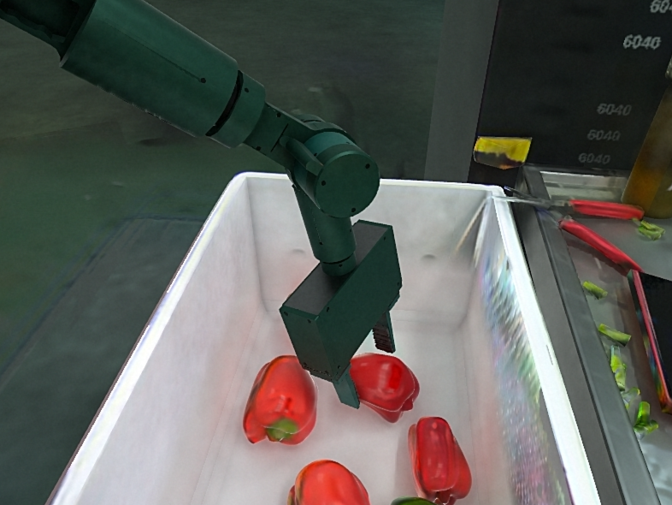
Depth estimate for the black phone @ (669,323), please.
approximately 0.454 m

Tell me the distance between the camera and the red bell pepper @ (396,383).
approximately 0.613 m

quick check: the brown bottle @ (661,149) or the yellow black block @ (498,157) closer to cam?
the brown bottle

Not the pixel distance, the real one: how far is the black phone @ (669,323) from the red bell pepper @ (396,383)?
approximately 0.290 m

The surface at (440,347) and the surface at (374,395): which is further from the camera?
the surface at (440,347)

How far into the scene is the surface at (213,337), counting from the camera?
approximately 0.580 m

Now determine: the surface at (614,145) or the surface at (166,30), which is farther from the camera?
the surface at (614,145)

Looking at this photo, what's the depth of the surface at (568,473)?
approximately 0.343 m

